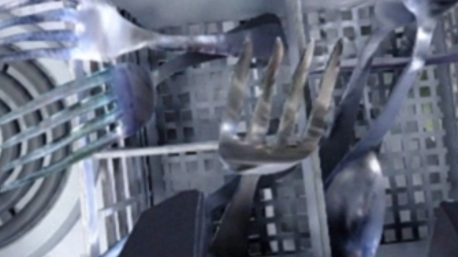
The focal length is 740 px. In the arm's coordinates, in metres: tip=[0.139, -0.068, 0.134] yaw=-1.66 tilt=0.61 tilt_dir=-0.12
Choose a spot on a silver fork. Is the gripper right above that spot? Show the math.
Silver fork: pixel (256, 160)
Where the gripper would land: (279, 176)
Offset right in the picture ≈ -0.011 m
Offset up in the picture ≈ 0.012 m
Picture right, in the arm's axes = (cos(yaw), sin(yaw)) = (cos(-1.66), sin(-1.66)) = (-0.089, -0.996)
Picture up, in the arm's axes = (-sin(yaw), cos(yaw)) = (0.996, -0.089)
Move = offset right × picture right + offset up × picture up = -0.011 × (-0.089, -0.996) + 0.012 × (0.996, -0.089) = (0.013, 0.010) m
Goal = tip + move = (0.139, -0.068) + (0.013, 0.010) = (0.152, -0.058) m
Length of the move = √(0.013² + 0.010²) = 0.016 m
Lined up (within 0.02 m)? 0.016 < 0.02, so yes
